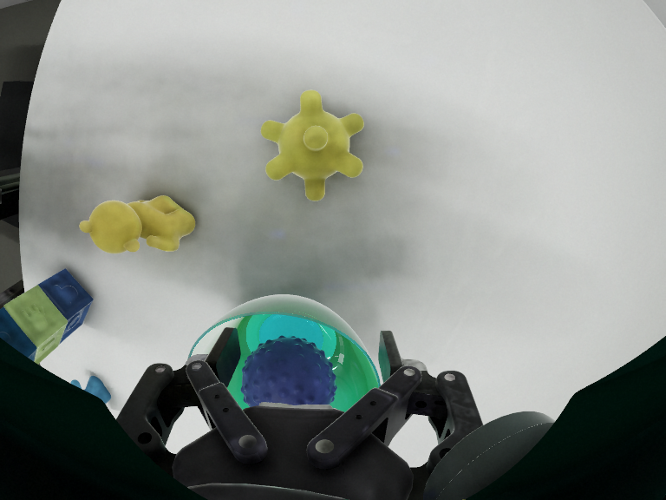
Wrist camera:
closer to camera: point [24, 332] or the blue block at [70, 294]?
point [24, 332]

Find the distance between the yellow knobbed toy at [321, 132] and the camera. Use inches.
6.6 inches

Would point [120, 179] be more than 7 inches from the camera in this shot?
yes

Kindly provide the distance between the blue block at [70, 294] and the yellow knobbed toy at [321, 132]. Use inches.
12.5 inches

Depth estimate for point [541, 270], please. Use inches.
10.9 inches

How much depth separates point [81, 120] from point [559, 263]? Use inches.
2.2 inches

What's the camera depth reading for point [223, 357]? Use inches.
5.8 inches

